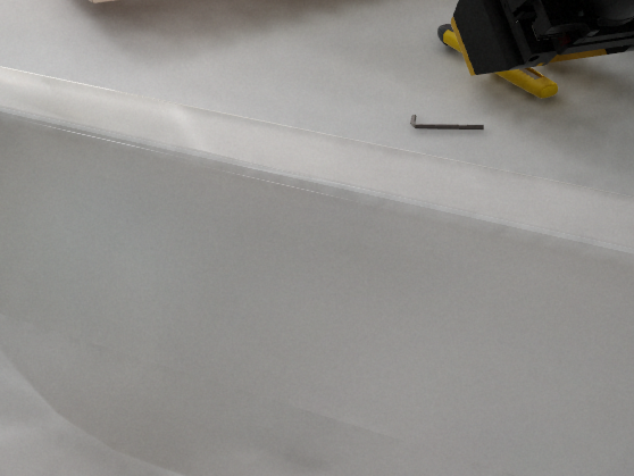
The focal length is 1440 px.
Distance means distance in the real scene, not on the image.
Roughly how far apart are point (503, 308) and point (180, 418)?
0.17 m

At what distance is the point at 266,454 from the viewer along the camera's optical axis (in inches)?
25.86

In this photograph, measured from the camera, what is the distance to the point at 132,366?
2.325ft

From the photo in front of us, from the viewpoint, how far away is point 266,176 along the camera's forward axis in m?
0.66

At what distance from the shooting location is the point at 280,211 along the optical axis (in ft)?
2.14

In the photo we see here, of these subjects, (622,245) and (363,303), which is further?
(363,303)

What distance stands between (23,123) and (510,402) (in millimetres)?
285

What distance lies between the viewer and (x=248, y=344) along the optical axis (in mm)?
678

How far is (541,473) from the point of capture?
2.003 feet

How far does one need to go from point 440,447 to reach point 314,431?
0.06m

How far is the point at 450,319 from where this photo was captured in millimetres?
622

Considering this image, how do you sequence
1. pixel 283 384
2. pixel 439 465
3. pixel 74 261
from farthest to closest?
pixel 74 261 > pixel 283 384 > pixel 439 465

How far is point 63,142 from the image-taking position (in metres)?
0.71

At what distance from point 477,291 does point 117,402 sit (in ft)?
0.64

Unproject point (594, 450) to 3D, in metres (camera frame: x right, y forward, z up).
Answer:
(0.115, 0.598, -0.088)

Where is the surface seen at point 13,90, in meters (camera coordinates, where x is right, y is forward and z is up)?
(-0.159, 0.753, 0.077)

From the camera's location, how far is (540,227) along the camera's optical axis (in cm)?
59.7

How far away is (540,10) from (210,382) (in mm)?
243

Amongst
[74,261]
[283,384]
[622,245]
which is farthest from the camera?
[74,261]

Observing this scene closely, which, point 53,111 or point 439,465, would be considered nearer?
point 439,465

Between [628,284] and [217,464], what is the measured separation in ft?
0.68

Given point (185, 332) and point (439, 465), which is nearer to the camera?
point (439, 465)

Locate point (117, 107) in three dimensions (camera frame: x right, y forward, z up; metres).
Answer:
(-0.101, 0.727, 0.066)
